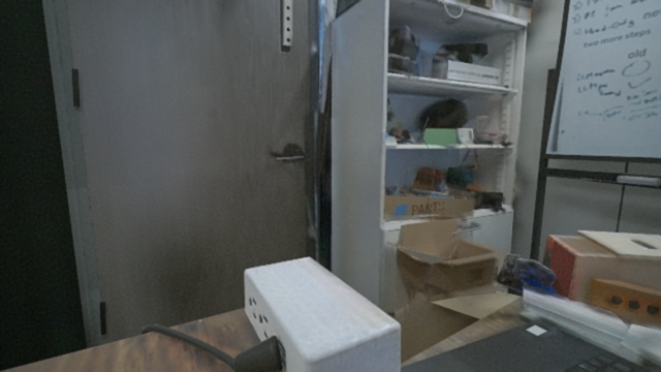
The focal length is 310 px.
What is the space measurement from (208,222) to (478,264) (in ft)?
3.673

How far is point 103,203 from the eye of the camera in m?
1.150

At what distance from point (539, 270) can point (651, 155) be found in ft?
3.506

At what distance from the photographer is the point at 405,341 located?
4.177 ft

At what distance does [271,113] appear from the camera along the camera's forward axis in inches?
56.25

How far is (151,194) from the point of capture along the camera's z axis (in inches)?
48.21

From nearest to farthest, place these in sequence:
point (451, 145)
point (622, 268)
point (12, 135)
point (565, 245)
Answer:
point (622, 268) < point (565, 245) < point (12, 135) < point (451, 145)

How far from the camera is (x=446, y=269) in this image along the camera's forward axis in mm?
1133

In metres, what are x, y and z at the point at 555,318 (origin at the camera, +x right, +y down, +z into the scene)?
(0.374, 0.221, 0.515)

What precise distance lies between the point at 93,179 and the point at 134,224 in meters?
0.218

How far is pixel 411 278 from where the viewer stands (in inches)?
47.83

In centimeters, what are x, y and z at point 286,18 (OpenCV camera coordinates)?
(-19.4, -74.3, 136.9)

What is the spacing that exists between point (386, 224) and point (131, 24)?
125.6cm

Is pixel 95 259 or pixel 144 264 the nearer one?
pixel 95 259

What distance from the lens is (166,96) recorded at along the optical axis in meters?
1.210

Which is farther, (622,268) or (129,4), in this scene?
(129,4)

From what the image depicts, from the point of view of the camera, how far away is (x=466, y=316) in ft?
3.903

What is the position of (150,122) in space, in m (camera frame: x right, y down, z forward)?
(-0.695, -0.245, 1.192)

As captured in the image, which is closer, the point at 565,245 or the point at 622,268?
the point at 622,268

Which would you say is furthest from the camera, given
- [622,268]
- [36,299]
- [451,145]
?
[451,145]

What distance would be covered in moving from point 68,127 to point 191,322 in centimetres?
114.9

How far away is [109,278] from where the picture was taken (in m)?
1.189

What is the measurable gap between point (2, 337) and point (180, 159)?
2.745 feet
